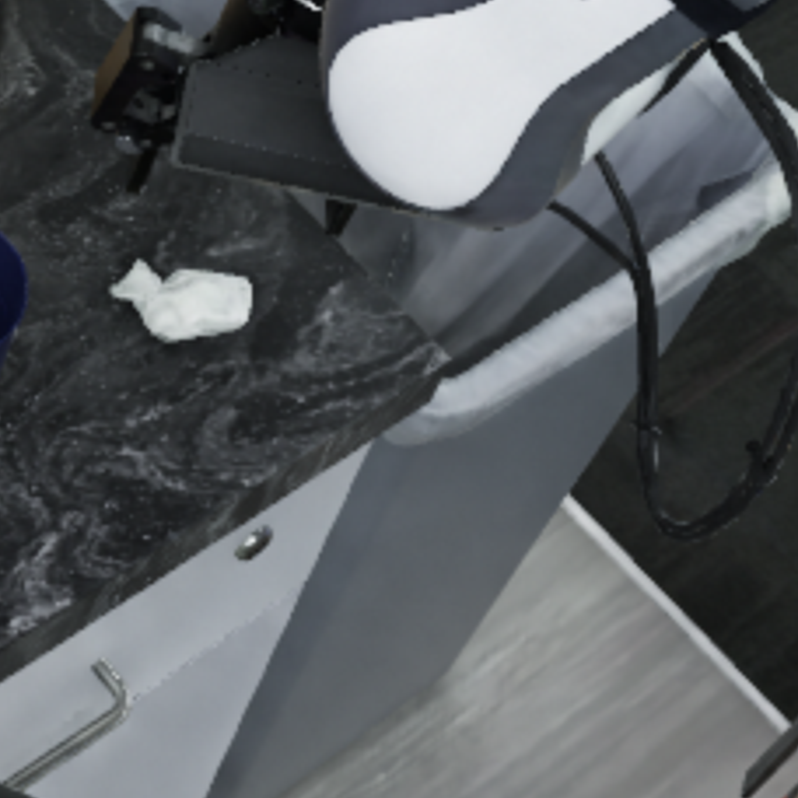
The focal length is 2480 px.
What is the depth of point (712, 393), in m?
2.310
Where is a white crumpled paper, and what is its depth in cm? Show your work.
Location: (229, 302)
Edges: (116, 295), (248, 317)
Apparent span = √((248 - 116)² + (317 - 295)²) = 134 px
True span ≈ 6.5 cm
Distance = focal length · true span / apparent span = 2480 · 6.5 / 134 = 120.3 cm
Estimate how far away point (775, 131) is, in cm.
85.3
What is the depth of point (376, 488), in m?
1.492
